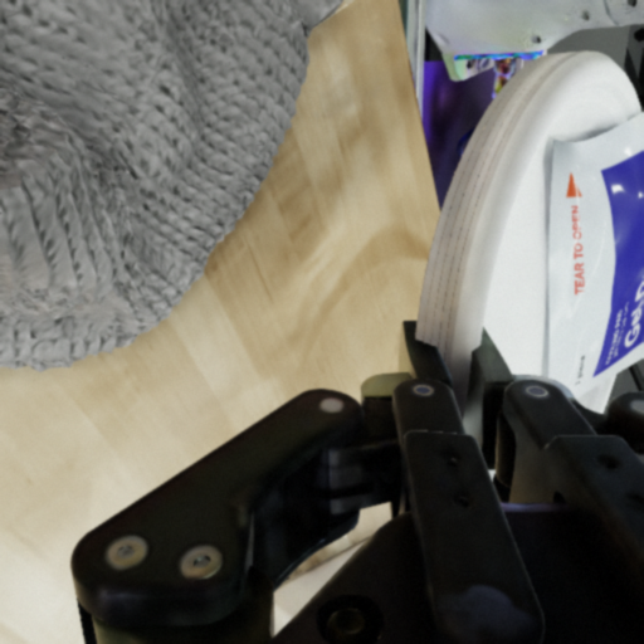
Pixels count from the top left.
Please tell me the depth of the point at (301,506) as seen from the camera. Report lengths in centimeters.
~11.9 centimeters
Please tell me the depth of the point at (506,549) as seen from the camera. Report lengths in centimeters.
~7.7 centimeters
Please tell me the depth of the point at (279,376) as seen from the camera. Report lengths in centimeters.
~34.4 centimeters
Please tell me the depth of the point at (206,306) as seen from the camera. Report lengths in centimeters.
~29.4 centimeters
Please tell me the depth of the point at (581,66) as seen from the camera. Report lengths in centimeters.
~16.7 centimeters
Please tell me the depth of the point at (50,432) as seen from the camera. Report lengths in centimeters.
~25.1 centimeters
